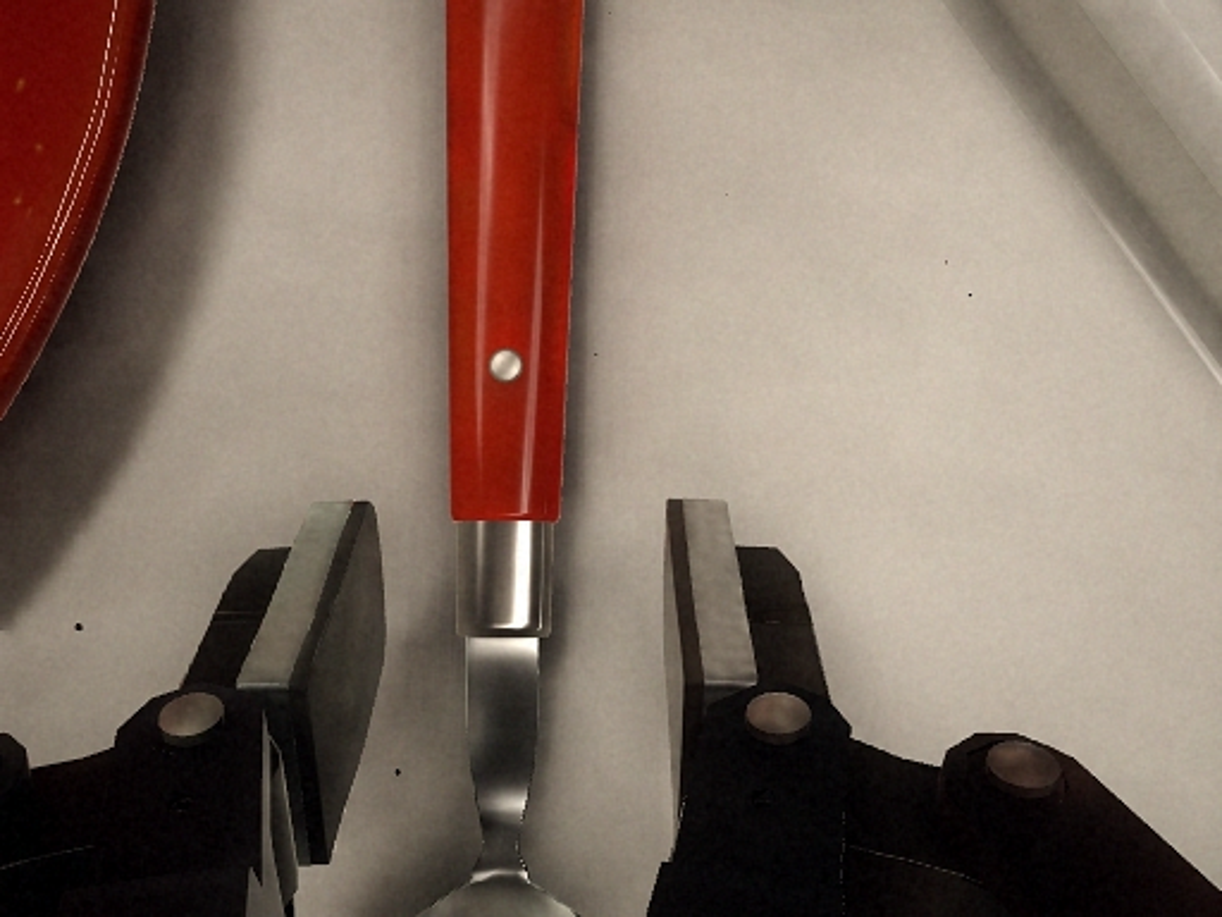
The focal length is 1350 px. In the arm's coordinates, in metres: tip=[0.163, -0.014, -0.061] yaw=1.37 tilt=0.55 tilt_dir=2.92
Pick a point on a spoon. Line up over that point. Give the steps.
Spoon: pixel (511, 490)
Going straight down, the gripper lands at: (525, 573)
Error right in the image ≈ -0.001 m
Error up in the image ≈ 0.011 m
Image right, in the arm's axes = (cos(yaw), sin(yaw)) = (cos(1.37), sin(1.37)) = (0.199, 0.980)
Image up, in the arm's axes = (-sin(yaw), cos(yaw)) = (-0.980, 0.199)
Move = error right × image right + error up × image up = -0.001 × (0.199, 0.980) + 0.011 × (-0.980, 0.199) = (-0.011, 0.001) m
Goal = tip + move = (0.163, -0.014) + (-0.011, 0.001) = (0.152, -0.013) m
Length of the move = √((-0.011)² + 0.001²) = 0.011 m
Lined up before moving (within 0.02 m)? 0.011 < 0.02, so yes
